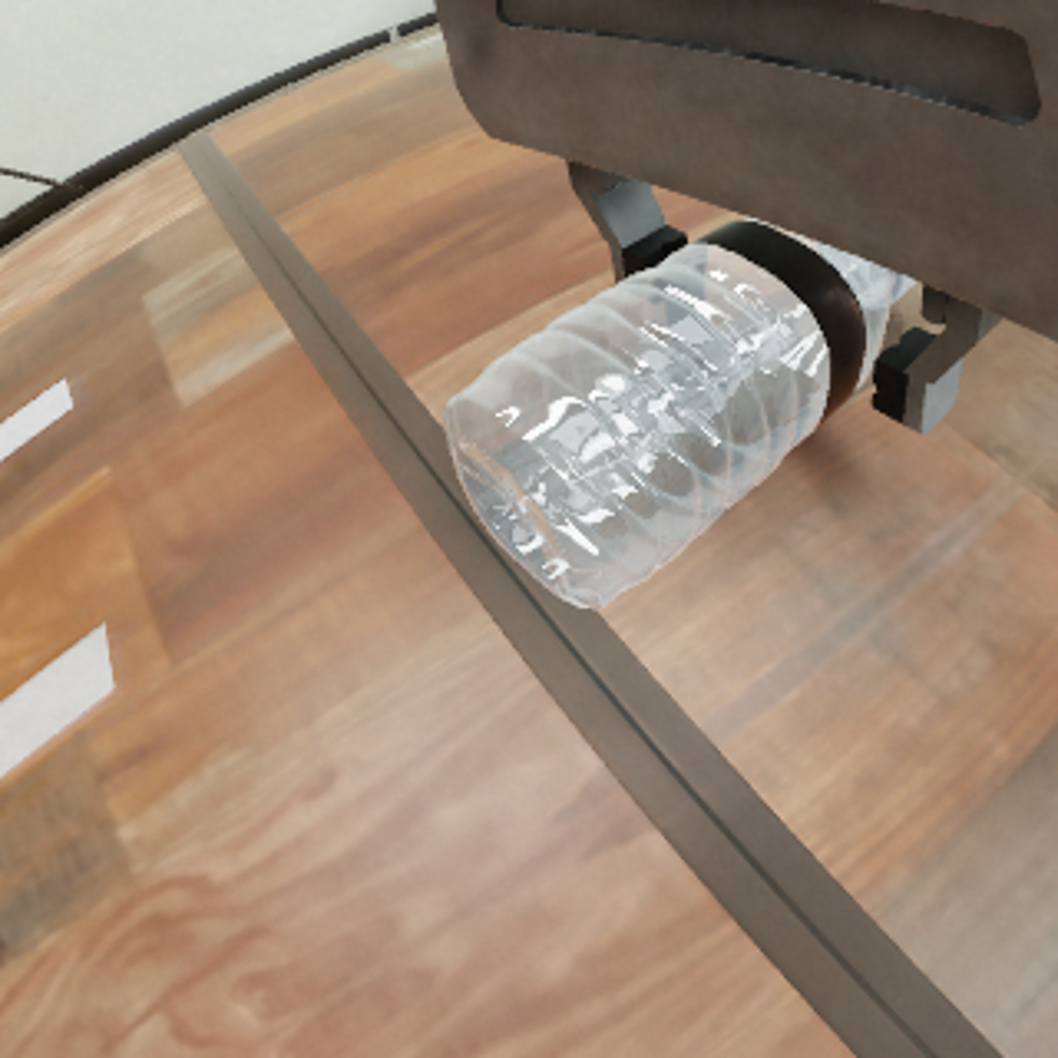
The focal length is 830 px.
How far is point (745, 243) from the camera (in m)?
0.20
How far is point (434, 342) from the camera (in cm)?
27.3
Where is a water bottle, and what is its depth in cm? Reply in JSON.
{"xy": [758, 362], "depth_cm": 18.5}
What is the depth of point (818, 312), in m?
0.20
